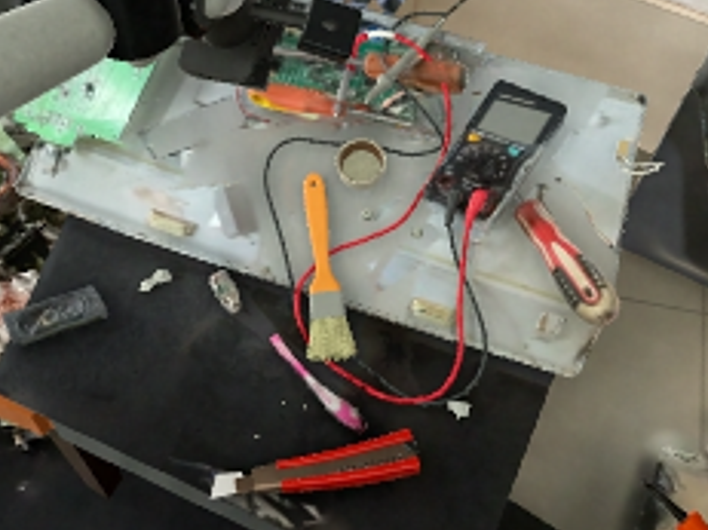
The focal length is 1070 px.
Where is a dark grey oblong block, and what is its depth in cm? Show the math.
Location: (56, 314)
Edge pixels: (9, 330), (101, 300)
Size in the image = √((101 − 9)² + (330 − 300)²) = 97 px
Physical size ≈ 8.7 cm
Distance = focal length × physical size / size in the image = 1070 × 8.7 / 97 = 96.0 cm
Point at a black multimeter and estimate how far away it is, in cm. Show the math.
Location: (455, 194)
Edge pixels: (460, 134), (526, 179)
Size in the image = √((526 − 460)² + (179 − 134)²) = 80 px
Physical size ≈ 7.1 cm
Distance = focal length × physical size / size in the image = 1070 × 7.1 / 80 = 95.0 cm
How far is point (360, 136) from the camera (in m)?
1.021
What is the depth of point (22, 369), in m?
0.972
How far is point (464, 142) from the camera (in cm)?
96.5
